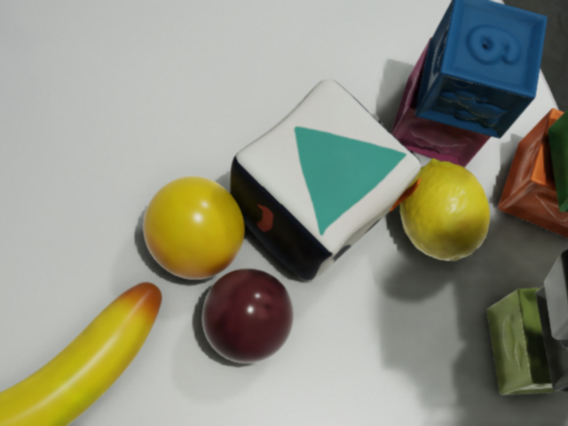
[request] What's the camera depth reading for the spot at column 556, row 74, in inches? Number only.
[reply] 58
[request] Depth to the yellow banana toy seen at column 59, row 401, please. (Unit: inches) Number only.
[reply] 17
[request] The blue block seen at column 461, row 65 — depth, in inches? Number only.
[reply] 18
